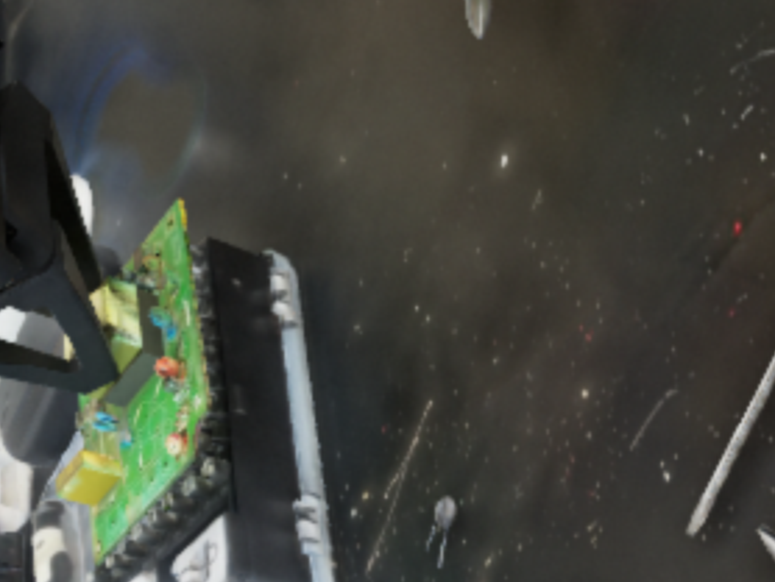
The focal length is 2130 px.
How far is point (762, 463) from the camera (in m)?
0.541
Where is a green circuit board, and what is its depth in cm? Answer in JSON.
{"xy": [163, 349], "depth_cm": 68.9}
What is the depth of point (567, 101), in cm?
65.3
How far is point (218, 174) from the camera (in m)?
0.855
